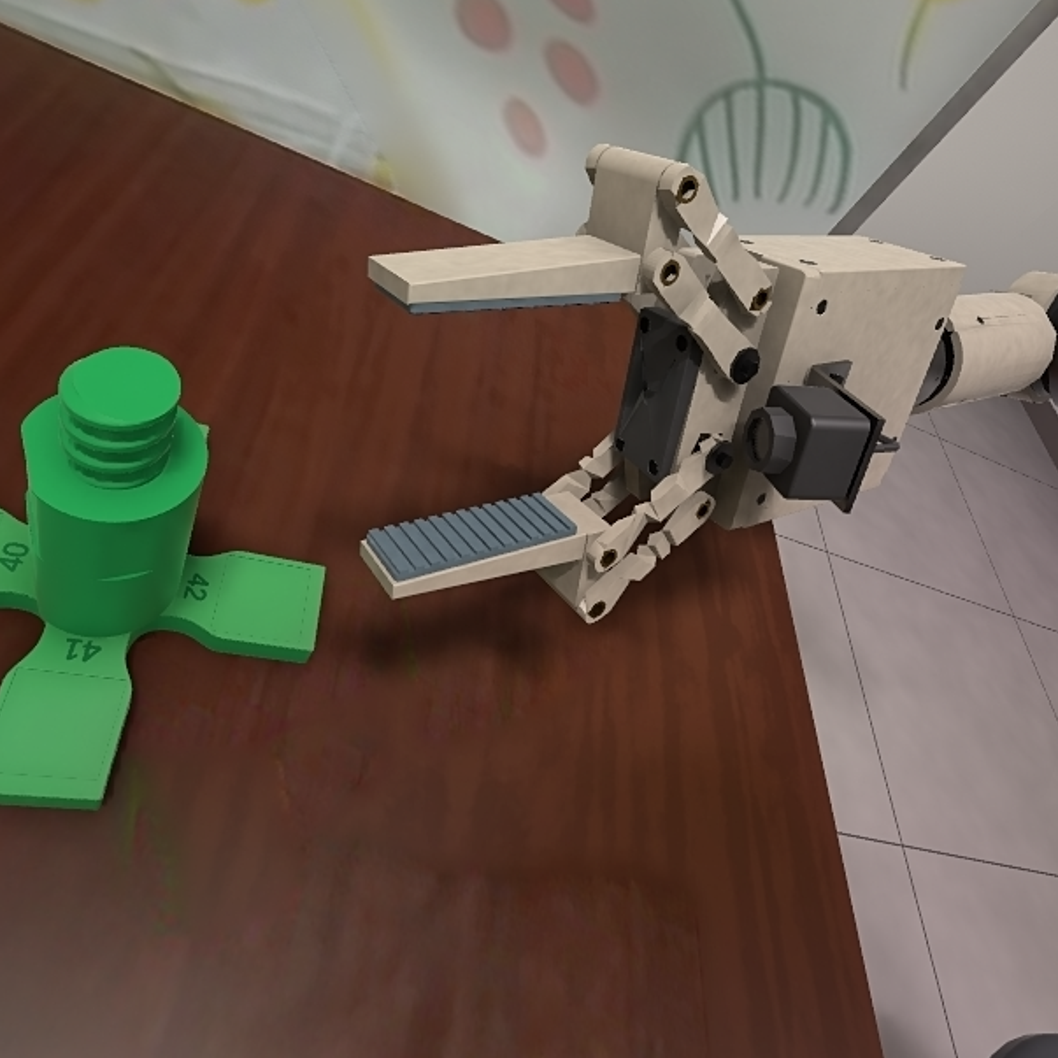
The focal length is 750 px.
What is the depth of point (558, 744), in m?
0.282
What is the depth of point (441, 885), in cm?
23.6
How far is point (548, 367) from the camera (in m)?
0.410
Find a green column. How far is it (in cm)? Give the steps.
Position in the image: (88, 578)
Edge pixels: (26, 497), (201, 486)
Size in pixels = √((201 - 26)² + (497 - 486)²) = 175 px
Actual size ≈ 4.3 cm
Distance from the camera = focal length × actual size / size in pixels = 750 × 4.3 / 175 = 18.4 cm
